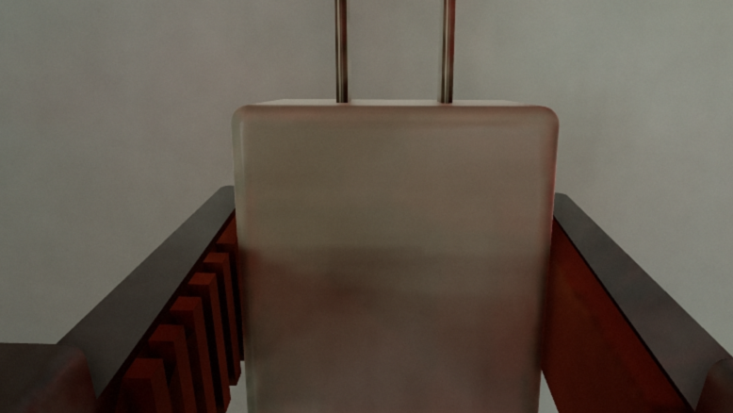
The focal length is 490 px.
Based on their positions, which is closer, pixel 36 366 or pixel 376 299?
pixel 36 366

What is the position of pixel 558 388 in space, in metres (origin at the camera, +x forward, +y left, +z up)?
(0.052, -0.020, -0.019)

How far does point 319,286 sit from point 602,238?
33 mm

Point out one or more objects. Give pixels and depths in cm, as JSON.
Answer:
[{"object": "white plug adapter", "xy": [404, 240], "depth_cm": 5.4}]

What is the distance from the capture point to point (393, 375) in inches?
2.29

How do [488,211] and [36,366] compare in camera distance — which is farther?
[488,211]

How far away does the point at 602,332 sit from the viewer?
4.2 centimetres

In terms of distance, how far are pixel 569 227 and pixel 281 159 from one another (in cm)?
3.5

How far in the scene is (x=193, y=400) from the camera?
0.147 feet

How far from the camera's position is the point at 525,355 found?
0.186 ft

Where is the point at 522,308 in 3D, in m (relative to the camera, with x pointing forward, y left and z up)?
(0.055, -0.018, -0.011)

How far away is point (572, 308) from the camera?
0.159 ft

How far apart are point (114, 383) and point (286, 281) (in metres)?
0.021

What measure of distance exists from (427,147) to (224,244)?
2.4 centimetres

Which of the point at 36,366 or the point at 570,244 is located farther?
the point at 570,244

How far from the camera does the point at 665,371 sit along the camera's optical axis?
0.122 ft

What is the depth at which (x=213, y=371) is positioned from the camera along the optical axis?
52mm

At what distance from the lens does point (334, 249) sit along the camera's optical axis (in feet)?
0.179
